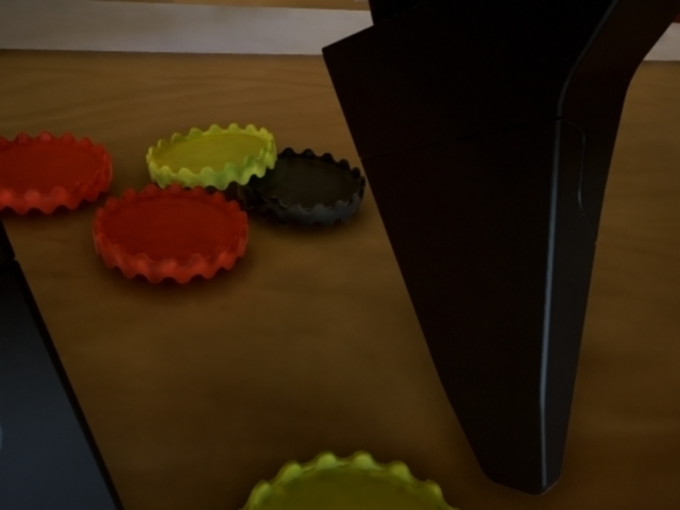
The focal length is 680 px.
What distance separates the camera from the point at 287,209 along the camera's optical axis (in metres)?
0.157

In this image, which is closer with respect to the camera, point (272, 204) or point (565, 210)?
point (565, 210)

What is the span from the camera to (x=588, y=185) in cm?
8.6

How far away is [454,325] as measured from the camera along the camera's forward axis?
9.8 cm

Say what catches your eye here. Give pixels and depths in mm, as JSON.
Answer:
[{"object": "red disc", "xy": [159, 249], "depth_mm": 137}, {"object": "black disc", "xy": [316, 179], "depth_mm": 172}]

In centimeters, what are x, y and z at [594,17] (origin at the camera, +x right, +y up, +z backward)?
(2.8, 2.6, -7.5)

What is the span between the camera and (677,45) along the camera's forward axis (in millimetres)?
368

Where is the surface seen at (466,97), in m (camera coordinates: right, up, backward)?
(0.017, 0.021, -0.091)

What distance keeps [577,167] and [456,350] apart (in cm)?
3.1

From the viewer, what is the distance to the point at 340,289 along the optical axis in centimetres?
14.1

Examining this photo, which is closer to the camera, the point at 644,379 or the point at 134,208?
the point at 644,379

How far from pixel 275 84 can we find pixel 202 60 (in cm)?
3.4

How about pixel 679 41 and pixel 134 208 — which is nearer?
pixel 134 208

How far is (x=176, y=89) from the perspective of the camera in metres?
0.227

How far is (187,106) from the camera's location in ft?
0.707

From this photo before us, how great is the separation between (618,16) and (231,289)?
0.288 feet

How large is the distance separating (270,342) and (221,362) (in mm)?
10

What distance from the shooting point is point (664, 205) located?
0.641 feet
